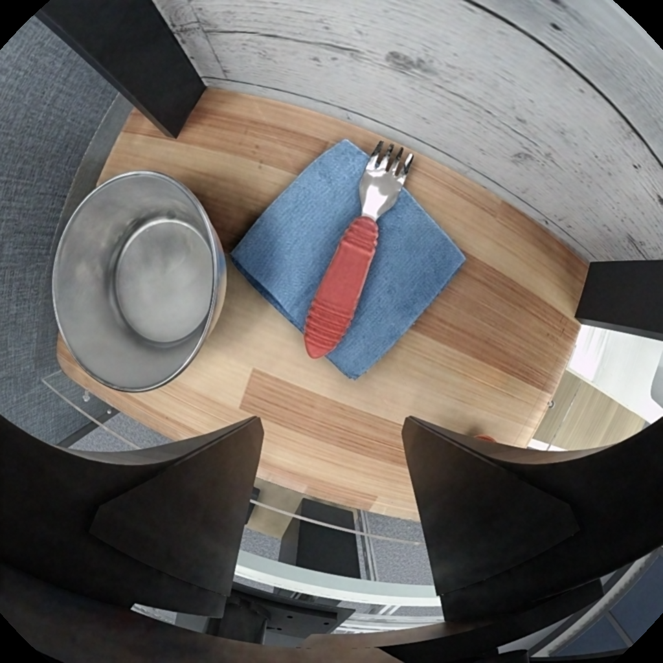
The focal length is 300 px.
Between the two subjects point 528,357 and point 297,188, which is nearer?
point 297,188

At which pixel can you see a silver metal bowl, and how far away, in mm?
(125, 235), 164 mm

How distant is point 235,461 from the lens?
8.4cm

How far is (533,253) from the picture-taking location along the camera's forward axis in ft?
0.578

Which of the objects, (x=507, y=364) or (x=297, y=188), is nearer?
(x=297, y=188)

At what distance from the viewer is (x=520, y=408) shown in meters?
0.193

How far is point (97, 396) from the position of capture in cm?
18.6

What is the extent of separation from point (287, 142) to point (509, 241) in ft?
0.532

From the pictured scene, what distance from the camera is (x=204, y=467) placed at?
0.062m

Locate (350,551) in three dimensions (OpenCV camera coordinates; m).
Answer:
(0.048, 0.551, 0.610)

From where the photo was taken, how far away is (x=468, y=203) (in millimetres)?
171

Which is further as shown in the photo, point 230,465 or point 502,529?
point 230,465

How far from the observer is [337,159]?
0.159 meters

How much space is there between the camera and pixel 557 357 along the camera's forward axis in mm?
188

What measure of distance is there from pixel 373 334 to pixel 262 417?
91 mm

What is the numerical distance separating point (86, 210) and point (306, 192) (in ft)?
0.442

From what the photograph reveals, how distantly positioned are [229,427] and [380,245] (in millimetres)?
128

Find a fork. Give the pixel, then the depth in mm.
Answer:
(382, 193), 161 mm

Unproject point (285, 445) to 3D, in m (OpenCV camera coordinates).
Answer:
(-0.031, 0.077, 0.193)
